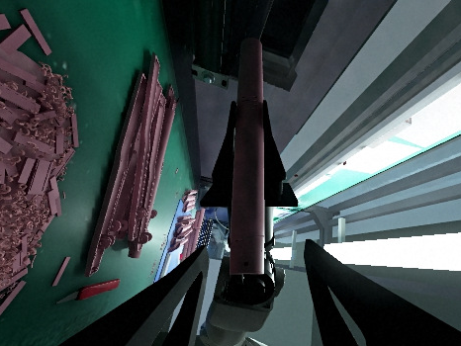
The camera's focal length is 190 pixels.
Pick whichever of the point at column 53, row 310 and the point at column 48, row 113 is closer to the fingertips.
(A) the point at column 53, row 310
(B) the point at column 48, row 113
B
